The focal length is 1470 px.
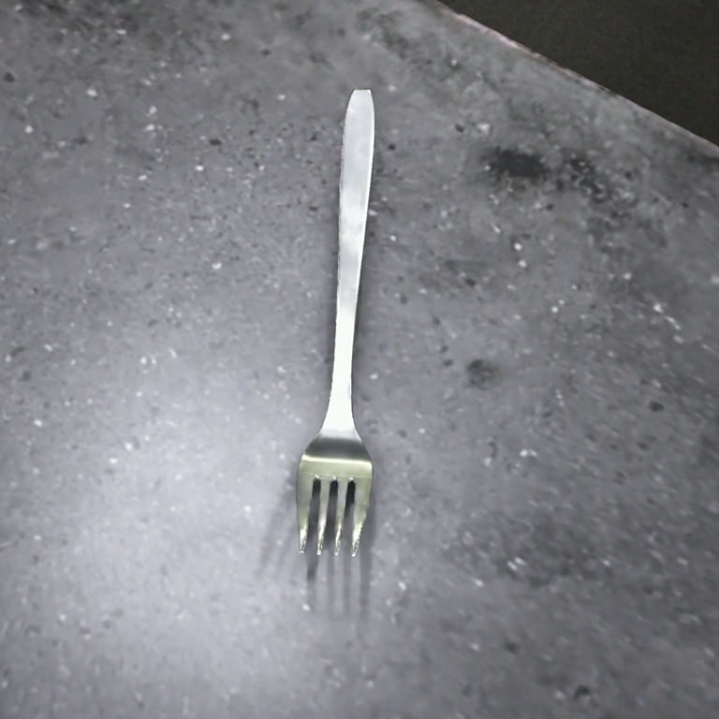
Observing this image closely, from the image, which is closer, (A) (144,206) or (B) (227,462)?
(B) (227,462)

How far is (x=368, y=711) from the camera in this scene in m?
0.428

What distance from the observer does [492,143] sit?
20.45 inches

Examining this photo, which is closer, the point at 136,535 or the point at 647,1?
the point at 136,535

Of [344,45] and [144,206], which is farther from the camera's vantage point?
[344,45]

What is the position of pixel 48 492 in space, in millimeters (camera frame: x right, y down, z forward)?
(-97, 42, 457)

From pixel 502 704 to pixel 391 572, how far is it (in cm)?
5.1

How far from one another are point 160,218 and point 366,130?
0.260ft

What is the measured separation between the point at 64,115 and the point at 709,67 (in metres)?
1.346

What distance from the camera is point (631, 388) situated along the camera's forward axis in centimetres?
47.7

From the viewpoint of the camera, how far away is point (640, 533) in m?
0.454

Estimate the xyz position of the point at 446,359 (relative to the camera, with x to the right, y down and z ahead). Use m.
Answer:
(0.028, 0.000, 0.480)

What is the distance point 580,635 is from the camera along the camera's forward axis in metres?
0.439

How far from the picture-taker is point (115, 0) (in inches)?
21.51

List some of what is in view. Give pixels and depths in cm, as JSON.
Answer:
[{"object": "silver fork", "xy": [338, 460], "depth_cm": 45.7}]

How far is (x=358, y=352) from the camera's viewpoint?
1.578 ft

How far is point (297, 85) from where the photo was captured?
53.0cm

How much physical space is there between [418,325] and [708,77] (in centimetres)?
134.4
